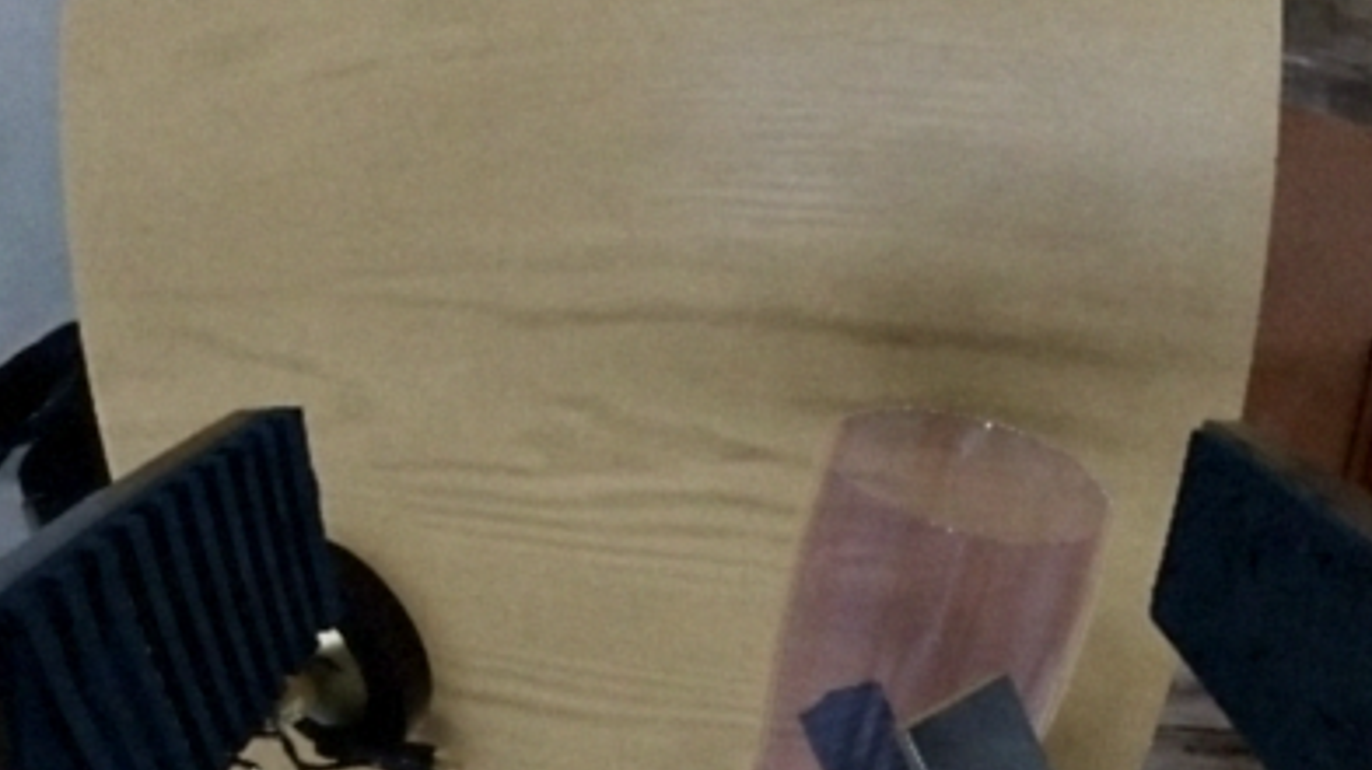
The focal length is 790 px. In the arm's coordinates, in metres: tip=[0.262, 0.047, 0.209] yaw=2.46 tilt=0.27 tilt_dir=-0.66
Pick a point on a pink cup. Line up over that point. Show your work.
Pink cup: pixel (939, 551)
Where the gripper would land: (898, 276)
Gap right in the image ≈ 0.020 m
Gap up in the image ≈ -0.038 m
Image right, in the arm's axes = (cos(yaw), sin(yaw)) = (cos(2.46), sin(2.46)) = (-0.777, 0.630)
Image up, in the arm's axes = (-sin(yaw), cos(yaw)) = (-0.630, -0.777)
Move = gap right × image right + gap up × image up = 0.020 × (-0.777, 0.630) + (-0.038) × (-0.630, -0.777) = (0.008, 0.042) m
Goal = tip + move = (0.262, 0.047) + (0.008, 0.042) = (0.270, 0.089) m
Length of the move = √(0.008² + 0.042²) = 0.043 m
Lined up before moving (within 0.02 m)? 0.043 ≥ 0.02, so no
